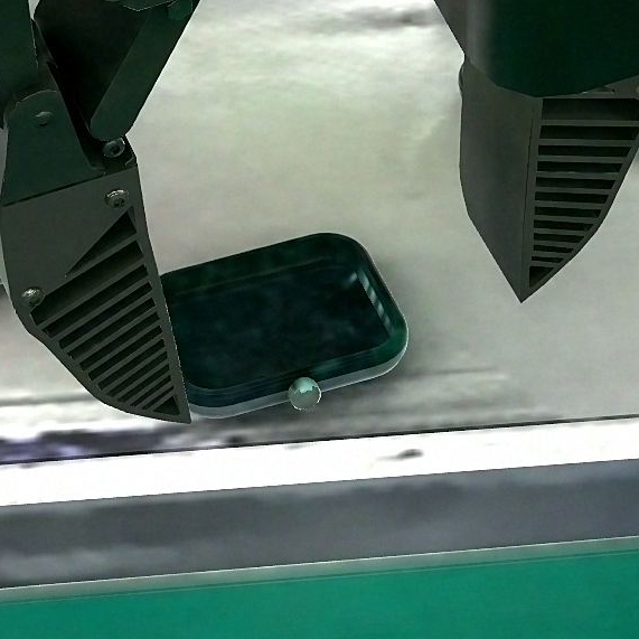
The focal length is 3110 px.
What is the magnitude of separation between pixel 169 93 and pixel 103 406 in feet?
0.312

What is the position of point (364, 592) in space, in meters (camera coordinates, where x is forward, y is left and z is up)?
(0.494, -0.007, -0.043)

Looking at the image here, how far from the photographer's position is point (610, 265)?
23.84 inches

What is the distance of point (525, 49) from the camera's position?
32.8 cm

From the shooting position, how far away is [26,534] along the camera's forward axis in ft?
1.870

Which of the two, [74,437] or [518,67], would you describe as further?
[74,437]

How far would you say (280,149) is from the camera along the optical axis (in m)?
0.637

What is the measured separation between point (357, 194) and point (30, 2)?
9.9 cm

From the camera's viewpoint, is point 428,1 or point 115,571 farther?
point 428,1

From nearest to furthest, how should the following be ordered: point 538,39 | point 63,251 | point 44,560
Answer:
point 538,39 < point 63,251 < point 44,560

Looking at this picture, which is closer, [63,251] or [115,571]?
[63,251]

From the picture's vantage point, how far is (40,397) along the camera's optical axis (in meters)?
0.586

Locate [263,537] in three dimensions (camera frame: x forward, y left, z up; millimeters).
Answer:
(574, 10, -40)

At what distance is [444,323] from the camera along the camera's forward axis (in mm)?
595

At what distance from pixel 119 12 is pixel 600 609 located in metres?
0.121

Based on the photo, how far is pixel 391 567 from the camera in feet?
1.635

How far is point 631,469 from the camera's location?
0.567 metres

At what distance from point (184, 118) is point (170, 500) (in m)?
0.110

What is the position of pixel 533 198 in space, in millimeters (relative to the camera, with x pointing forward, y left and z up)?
(510, -35, 20)

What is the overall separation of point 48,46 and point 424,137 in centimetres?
17.8

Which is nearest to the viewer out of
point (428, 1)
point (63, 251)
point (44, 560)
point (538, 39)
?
point (538, 39)

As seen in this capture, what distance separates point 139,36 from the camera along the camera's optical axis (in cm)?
45.0

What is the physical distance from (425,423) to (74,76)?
137mm
